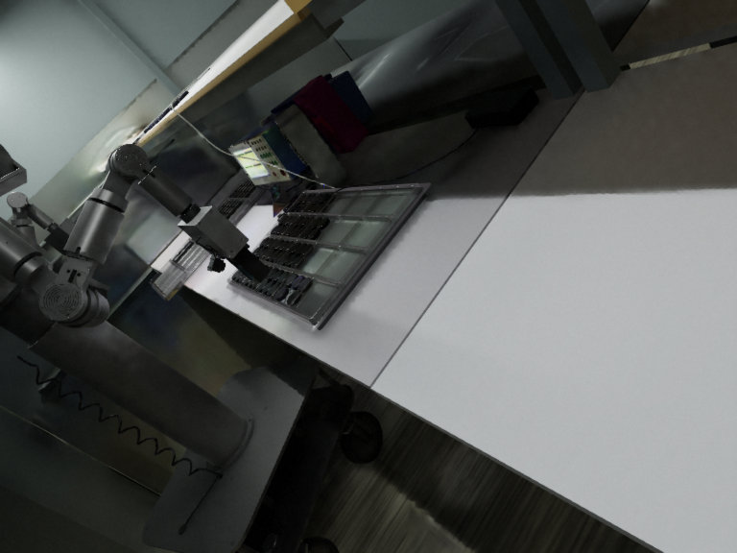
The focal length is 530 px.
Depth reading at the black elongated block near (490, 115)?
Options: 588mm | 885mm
885mm
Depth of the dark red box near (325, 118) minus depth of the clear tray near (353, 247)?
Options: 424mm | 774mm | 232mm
424mm
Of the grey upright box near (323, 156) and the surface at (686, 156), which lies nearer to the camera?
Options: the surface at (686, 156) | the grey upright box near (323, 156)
the surface at (686, 156)
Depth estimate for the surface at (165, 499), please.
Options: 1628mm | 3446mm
1628mm
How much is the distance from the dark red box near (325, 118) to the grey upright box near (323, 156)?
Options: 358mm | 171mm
171mm
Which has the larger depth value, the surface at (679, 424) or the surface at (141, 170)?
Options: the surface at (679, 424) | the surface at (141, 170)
the surface at (141, 170)
